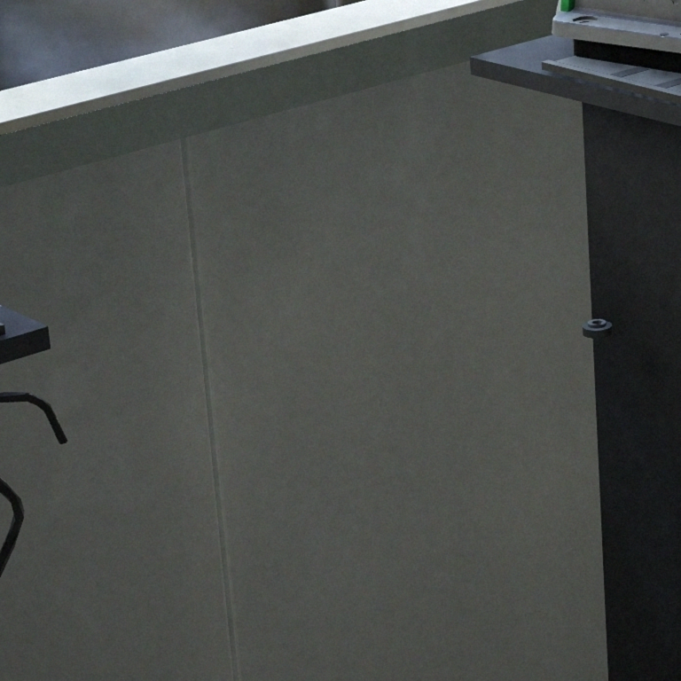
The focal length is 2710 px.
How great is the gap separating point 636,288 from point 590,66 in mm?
161

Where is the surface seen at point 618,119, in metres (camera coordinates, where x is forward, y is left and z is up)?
(1.754, -0.180, 0.143)

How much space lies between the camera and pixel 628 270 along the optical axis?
178.6 centimetres

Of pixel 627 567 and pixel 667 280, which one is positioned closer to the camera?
pixel 667 280

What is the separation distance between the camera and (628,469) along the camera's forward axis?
1.842 m

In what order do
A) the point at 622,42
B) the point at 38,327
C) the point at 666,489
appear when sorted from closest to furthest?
1. the point at 38,327
2. the point at 622,42
3. the point at 666,489

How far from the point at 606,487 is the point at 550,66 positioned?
315mm

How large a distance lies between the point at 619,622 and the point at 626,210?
30.8 centimetres

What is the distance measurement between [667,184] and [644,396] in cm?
15.6

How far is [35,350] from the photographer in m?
1.343

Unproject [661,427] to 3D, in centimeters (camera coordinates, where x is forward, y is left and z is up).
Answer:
(180.2, -21.3, -5.8)

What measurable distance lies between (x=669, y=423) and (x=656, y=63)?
0.819 ft

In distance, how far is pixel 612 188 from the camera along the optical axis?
1777 mm

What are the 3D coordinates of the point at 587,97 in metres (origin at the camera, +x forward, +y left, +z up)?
(1.696, -0.154, 0.152)

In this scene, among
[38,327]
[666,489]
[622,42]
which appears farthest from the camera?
[666,489]

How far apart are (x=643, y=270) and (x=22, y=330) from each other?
561 millimetres

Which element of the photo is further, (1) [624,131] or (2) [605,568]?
(2) [605,568]

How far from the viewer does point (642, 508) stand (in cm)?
184.0

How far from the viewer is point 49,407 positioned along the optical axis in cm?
130.6

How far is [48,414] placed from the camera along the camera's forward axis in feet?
4.296

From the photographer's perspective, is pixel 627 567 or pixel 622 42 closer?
pixel 622 42

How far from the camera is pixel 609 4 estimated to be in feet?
5.632

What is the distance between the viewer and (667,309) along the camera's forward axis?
5.789 ft
